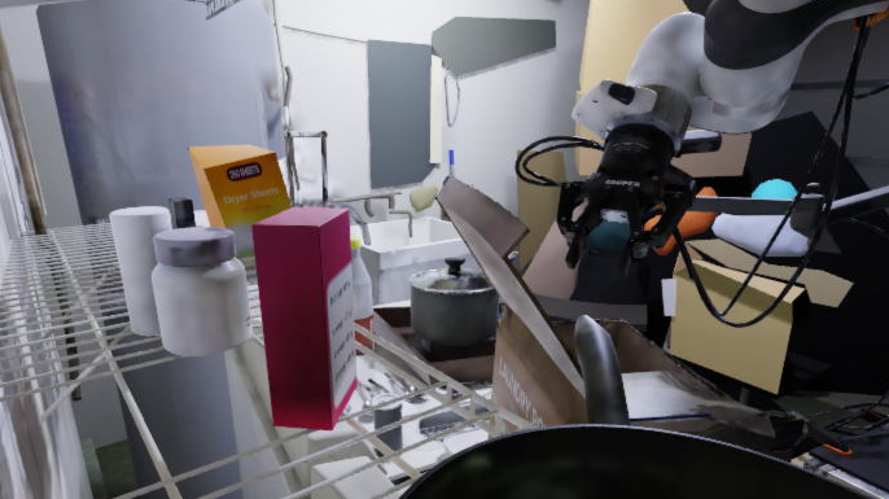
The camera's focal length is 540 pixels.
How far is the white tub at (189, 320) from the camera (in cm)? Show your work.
Actual span: about 7.4 cm
Edges: (197, 267), (207, 354)
Span in the image = sqrt((207 - 197)^2 + (354 - 267)^2) = 88 px
Distance from the camera = focal length * actual span / span in the image = 540 * 7.4 / 88 = 45.4 cm
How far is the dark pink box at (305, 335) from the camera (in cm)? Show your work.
Actual span: about 14.0 cm
Edges: (299, 207), (310, 428)
Span in the image = sqrt((310 - 299)^2 + (428 - 207)^2) = 221 px
Distance from the camera = focal length * actual span / span in the image = 540 * 14.0 / 221 = 34.2 cm
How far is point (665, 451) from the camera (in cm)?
23.8
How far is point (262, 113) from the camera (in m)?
1.510
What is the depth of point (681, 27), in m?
0.655
